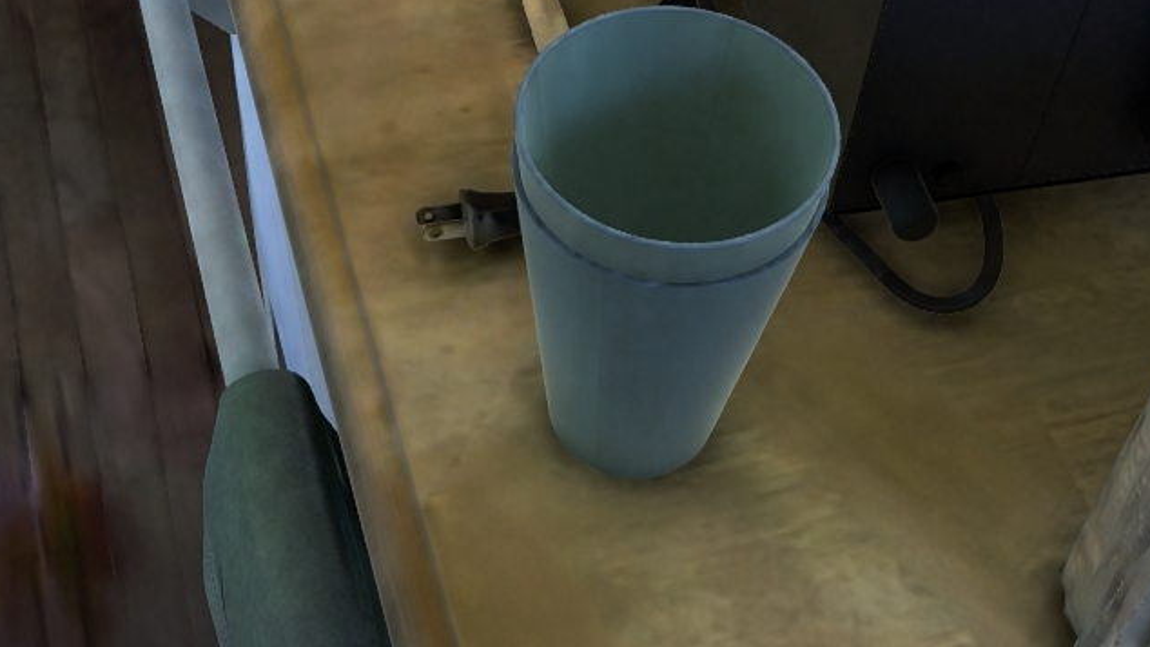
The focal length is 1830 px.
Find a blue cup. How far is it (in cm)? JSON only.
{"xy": [633, 93], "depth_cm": 54.7}
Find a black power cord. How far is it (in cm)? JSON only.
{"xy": [991, 218], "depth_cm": 61.5}
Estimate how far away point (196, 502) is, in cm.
161.7
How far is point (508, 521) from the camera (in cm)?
58.5
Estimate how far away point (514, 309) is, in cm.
63.8
